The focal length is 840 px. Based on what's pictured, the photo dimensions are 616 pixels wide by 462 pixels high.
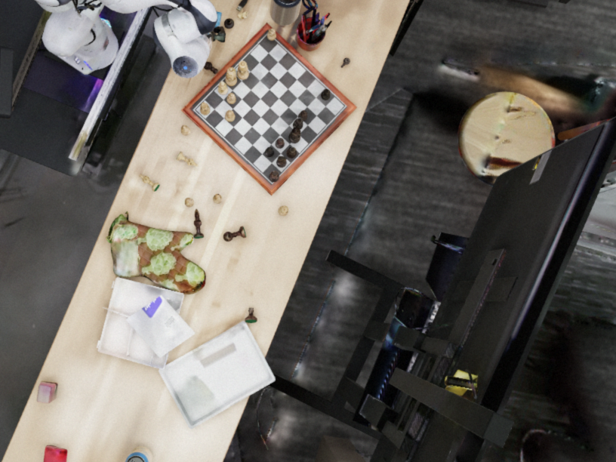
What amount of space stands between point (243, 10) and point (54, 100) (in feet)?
2.18

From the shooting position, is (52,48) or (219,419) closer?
(52,48)

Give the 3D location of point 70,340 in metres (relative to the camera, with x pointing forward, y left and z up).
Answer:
(2.446, 0.699, -0.324)

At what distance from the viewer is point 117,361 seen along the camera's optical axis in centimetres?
245.1

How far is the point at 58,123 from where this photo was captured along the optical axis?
262.2cm

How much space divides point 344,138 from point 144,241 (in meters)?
0.68

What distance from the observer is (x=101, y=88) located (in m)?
2.60

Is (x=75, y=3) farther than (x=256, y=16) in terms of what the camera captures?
No

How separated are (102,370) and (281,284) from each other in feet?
1.91

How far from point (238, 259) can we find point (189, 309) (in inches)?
8.15

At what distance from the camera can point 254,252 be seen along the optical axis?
8.207 ft

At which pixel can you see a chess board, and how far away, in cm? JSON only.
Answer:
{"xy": [291, 75], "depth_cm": 252.8}

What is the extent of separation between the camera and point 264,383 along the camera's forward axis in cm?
246.1

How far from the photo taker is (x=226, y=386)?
2465mm

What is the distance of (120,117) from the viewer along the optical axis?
11.093 ft

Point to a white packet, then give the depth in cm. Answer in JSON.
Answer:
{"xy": [169, 331], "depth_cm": 242.0}

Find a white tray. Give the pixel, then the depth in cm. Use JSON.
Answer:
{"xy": [241, 377], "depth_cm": 247.0}

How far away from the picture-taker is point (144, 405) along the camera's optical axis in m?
2.45

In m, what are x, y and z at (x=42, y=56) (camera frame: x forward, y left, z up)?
(2.622, 0.843, 0.553)
